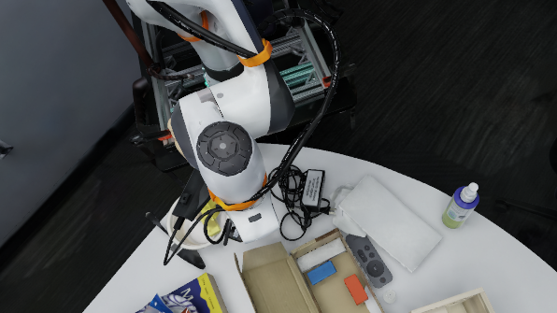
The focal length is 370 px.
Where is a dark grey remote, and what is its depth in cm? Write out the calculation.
Location: (369, 260)
Edges: (355, 235), (385, 284)
Span in pixels = √((385 - 355)² + (284 - 235)²) = 57 px
Physical span ≈ 13.1 cm
Depth = focal length × physical span / span in pixels = 370 × 13.1 / 57 = 85.0 cm
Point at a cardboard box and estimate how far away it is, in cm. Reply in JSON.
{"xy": [279, 304], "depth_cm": 76.2}
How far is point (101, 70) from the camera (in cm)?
179.2
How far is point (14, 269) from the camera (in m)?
1.792
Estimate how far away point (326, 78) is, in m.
1.030
